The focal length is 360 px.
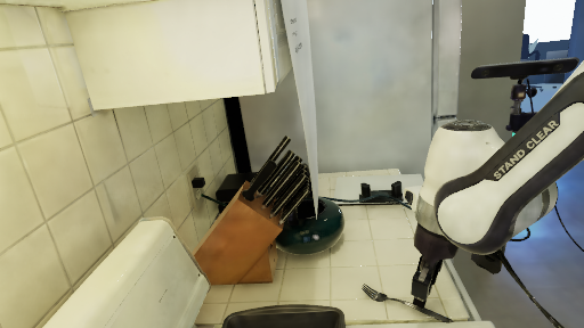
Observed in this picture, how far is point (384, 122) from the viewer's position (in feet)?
4.402

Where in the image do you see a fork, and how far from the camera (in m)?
[427, 311], 0.705 m

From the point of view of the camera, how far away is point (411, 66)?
4.146 ft

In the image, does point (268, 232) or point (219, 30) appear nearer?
point (219, 30)

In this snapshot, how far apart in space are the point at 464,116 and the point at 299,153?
1293 mm

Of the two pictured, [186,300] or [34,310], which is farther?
[186,300]

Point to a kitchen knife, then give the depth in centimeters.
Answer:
(274, 194), 78.6 centimeters

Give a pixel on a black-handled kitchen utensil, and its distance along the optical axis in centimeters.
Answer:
[259, 181], 77.2 centimeters

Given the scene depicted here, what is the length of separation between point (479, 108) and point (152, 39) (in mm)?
2092

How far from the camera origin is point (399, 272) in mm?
830

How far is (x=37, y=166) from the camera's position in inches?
19.15

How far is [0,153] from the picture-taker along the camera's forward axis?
43.5 centimetres

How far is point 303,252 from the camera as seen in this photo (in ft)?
2.988

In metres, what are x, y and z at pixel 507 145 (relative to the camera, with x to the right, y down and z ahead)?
(0.236, -0.021, 0.401)

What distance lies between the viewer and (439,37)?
122.5 centimetres

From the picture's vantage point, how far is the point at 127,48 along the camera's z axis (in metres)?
0.561

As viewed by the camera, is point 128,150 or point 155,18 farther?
point 128,150

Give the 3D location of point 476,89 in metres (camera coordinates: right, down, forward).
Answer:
(1.074, -0.436, 2.128)

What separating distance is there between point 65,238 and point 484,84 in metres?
2.218

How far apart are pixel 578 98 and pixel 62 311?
61.0cm
